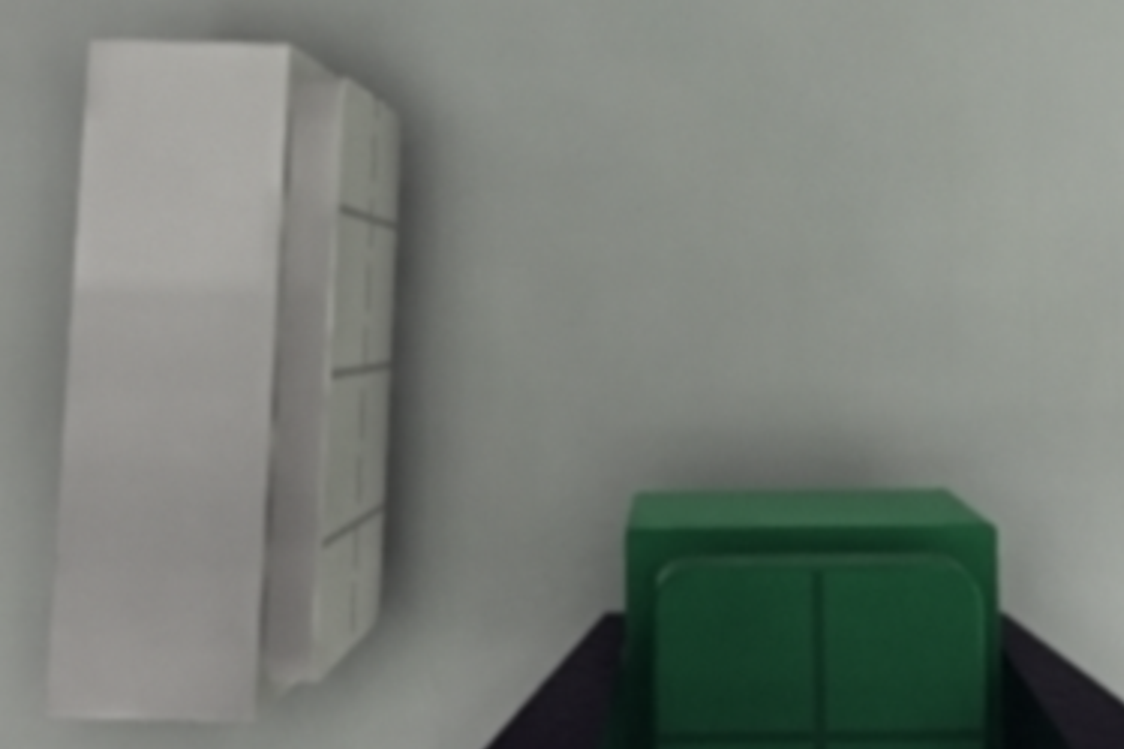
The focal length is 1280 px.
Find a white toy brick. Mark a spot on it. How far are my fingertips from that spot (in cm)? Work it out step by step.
Where the fingertips would meet: at (801, 649), depth ≈ 11.8 cm
White toy brick: at (277, 329), depth ≈ 12.2 cm
Forward = object depth − fingertip depth = 12.2 − 11.8 = 0.4 cm
Right of the fingertips ≈ -4.9 cm
Down from the fingertips ≈ -2.9 cm
Distance = √(forward² + right² + down²) = √(0.4² + (-4.9)² + (-2.9)²) = 5.7 cm
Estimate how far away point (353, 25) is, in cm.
15.6
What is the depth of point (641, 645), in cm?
10.7
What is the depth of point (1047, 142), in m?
0.155
